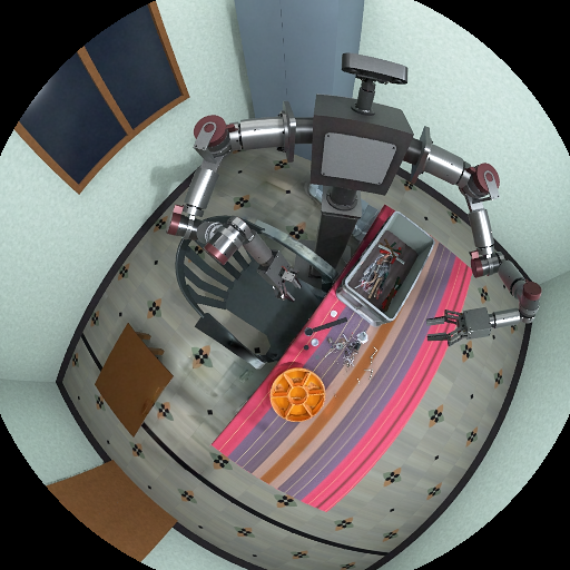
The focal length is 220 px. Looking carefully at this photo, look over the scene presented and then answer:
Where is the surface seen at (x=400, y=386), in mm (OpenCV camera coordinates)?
(487, 431, 752)

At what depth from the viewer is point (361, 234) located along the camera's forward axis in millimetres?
1549

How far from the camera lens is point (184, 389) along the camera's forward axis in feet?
4.559

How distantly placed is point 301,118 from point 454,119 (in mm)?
1622

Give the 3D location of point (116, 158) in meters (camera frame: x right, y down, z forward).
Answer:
(-1.306, -0.978, 1.100)

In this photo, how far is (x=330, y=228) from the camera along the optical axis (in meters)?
0.939

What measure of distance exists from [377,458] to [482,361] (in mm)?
1518

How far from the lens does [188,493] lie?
1.086 metres

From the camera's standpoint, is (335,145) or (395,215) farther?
(395,215)

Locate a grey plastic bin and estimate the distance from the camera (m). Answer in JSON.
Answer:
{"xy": [410, 244], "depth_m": 0.884}

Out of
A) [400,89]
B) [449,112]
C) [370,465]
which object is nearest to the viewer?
[370,465]

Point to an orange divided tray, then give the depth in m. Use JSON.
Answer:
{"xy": [294, 403], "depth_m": 0.724}

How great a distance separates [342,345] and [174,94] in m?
2.144

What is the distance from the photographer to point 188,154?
5.563 feet

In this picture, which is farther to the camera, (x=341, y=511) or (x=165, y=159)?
(x=165, y=159)

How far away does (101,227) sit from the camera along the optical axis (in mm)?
1334

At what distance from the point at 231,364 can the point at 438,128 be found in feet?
8.360

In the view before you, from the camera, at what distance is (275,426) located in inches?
29.06

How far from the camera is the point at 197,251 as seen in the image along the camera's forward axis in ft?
5.653
